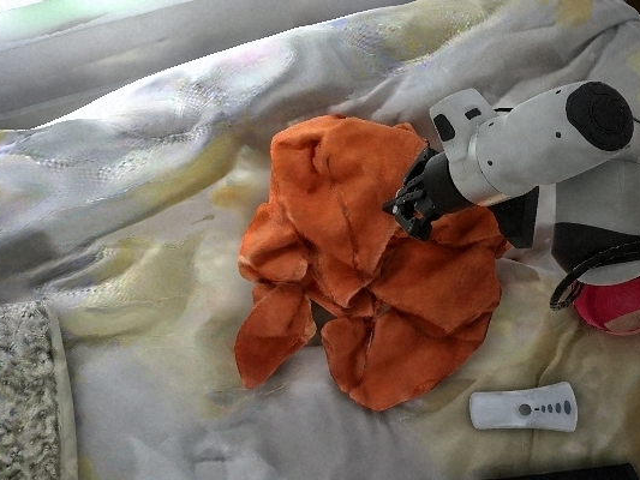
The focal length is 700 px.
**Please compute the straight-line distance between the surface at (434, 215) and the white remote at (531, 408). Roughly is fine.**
28 cm

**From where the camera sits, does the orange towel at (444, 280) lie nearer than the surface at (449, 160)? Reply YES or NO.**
NO

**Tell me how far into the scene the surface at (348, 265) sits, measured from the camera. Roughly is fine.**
97 cm

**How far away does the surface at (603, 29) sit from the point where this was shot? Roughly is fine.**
110 cm

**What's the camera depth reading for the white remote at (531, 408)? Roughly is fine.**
89 cm

